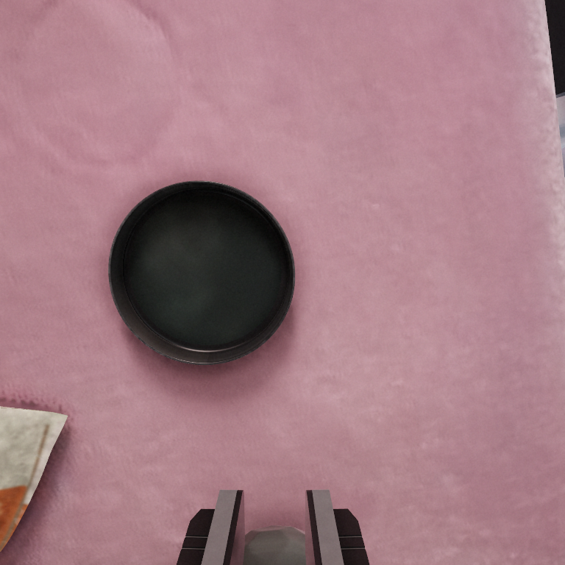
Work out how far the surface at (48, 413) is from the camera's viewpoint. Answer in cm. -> 22.5 cm or so.
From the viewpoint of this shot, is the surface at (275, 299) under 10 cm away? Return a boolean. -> False
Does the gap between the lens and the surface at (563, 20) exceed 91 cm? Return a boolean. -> False
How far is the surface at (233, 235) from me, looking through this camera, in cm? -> Looks like 21.4 cm.
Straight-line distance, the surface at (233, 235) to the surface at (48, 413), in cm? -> About 12.3 cm apart.
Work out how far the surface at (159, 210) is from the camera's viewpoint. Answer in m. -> About 0.212 m.
